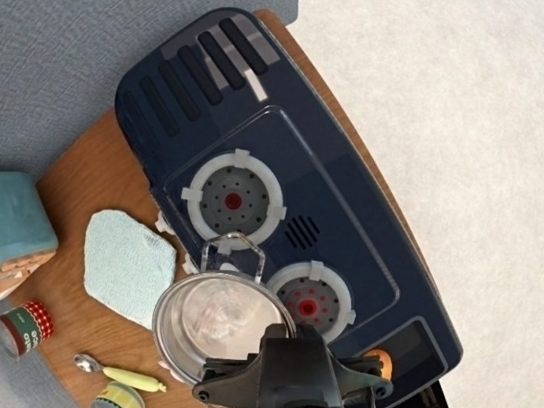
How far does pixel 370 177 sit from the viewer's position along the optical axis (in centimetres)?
22.9

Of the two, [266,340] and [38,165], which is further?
[38,165]

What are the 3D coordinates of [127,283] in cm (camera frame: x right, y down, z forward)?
(-16.7, 9.1, 29.1)

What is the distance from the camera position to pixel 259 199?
23.1 cm

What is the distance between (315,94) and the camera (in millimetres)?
228

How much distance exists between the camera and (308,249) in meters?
0.233

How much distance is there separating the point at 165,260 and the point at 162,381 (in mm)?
179

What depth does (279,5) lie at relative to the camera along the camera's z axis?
12.31 inches

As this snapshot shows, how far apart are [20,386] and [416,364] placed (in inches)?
25.72

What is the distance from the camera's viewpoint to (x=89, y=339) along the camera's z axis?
31.1 centimetres

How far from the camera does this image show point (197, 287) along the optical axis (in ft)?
0.666

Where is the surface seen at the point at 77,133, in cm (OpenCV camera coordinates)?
(-26.0, -9.3, 31.1)

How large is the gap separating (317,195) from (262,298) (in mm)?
92

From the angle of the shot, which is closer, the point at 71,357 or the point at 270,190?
the point at 270,190

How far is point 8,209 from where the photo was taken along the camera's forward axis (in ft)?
0.712

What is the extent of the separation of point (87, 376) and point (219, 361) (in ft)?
1.164

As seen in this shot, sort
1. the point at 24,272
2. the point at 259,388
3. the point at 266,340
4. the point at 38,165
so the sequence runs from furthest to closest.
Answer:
the point at 38,165 → the point at 24,272 → the point at 266,340 → the point at 259,388
